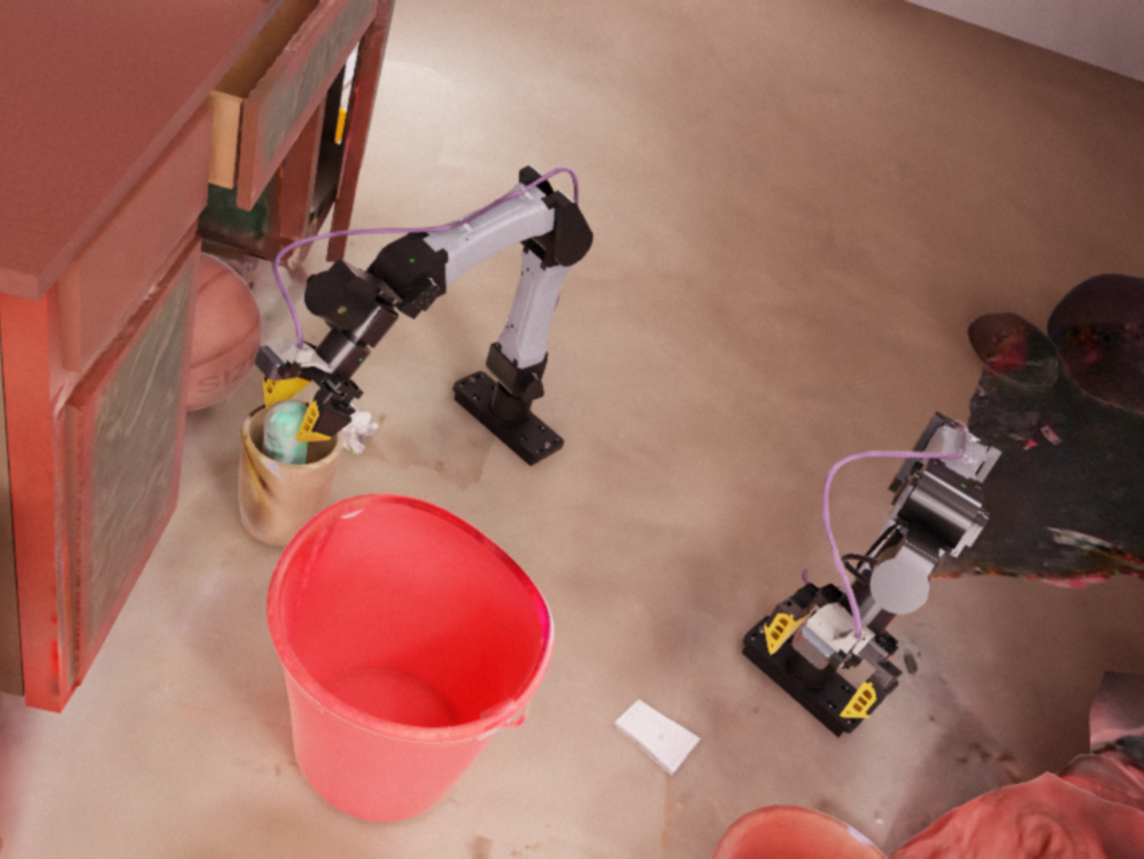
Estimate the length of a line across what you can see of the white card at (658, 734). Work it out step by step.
Real size ≈ 9.6 cm
Edges: (629, 709), (685, 756)
Apparent size = √((685 - 629)² + (756 - 709)²) = 73 px
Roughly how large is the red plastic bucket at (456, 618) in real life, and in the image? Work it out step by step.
Real size ≈ 29.9 cm
Edges: (289, 543), (484, 748)
Apparent size = √((484 - 289)² + (748 - 543)²) = 283 px
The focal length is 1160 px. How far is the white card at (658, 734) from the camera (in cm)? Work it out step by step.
Depth = focal length × real size / apparent size = 1160 × 9.6 / 73 = 152.5 cm
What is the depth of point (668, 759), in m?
1.512
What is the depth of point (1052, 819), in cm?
142.2
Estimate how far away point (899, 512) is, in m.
1.226
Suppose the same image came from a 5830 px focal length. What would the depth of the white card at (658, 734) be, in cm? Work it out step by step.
Depth = focal length × real size / apparent size = 5830 × 9.6 / 73 = 766.7 cm
